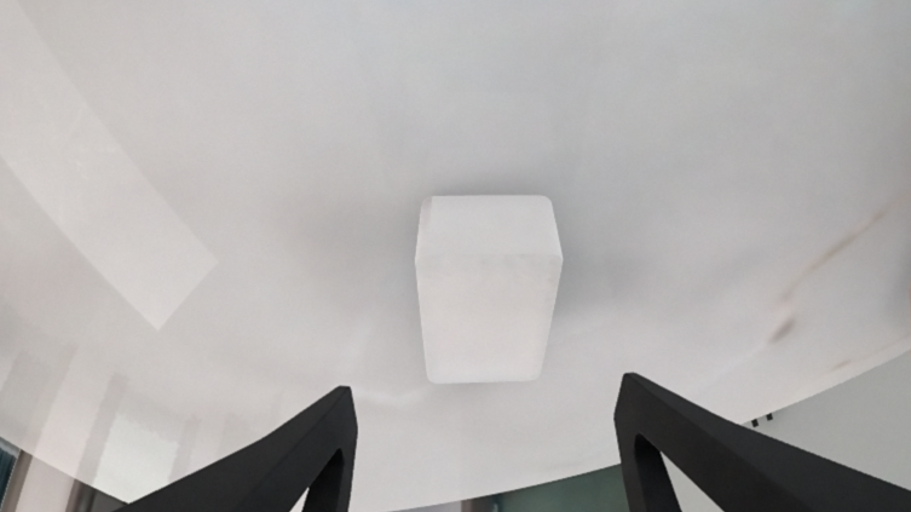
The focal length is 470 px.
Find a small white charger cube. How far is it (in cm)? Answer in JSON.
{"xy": [514, 264], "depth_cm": 10.1}
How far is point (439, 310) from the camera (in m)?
0.113
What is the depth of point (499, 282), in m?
0.106
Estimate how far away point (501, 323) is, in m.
0.117
